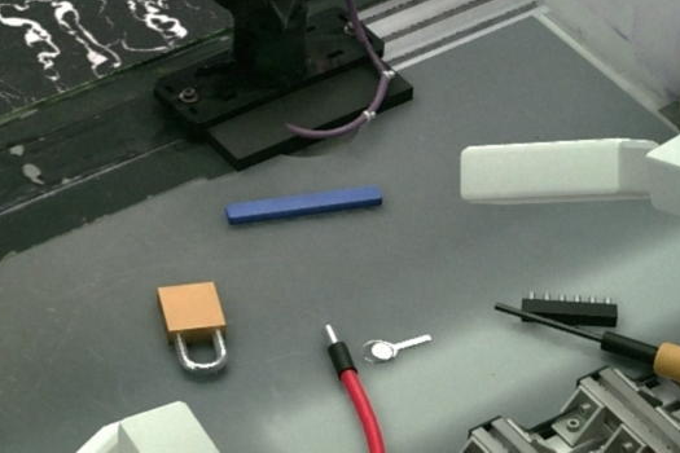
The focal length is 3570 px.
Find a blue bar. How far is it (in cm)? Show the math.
Location: (284, 205)
Edge pixels: (225, 215), (382, 195)
Size in pixels = √((382 − 225)² + (215 − 195)²) = 158 px
True size ≈ 13.1 cm
Depth = focal length × true size ÷ size in pixels = 3570 × 13.1 ÷ 158 = 296.0 cm
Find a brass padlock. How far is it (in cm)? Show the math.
Location: (176, 303)
Edge pixels: (165, 335), (225, 320)
Size in pixels = √((225 − 165)² + (335 − 320)²) = 62 px
True size ≈ 4.8 cm
Depth = focal length × true size ÷ size in pixels = 3570 × 4.8 ÷ 62 = 276.4 cm
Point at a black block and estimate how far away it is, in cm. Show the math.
Location: (601, 316)
Edge pixels: (522, 305), (617, 313)
Size in pixels = √((617 − 522)² + (313 − 305)²) = 95 px
True size ≈ 7.5 cm
Depth = focal length × true size ÷ size in pixels = 3570 × 7.5 ÷ 95 = 281.8 cm
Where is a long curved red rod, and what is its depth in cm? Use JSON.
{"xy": [346, 365], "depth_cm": 274.0}
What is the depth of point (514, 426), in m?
2.691
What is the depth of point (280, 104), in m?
2.999
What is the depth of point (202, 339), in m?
2.781
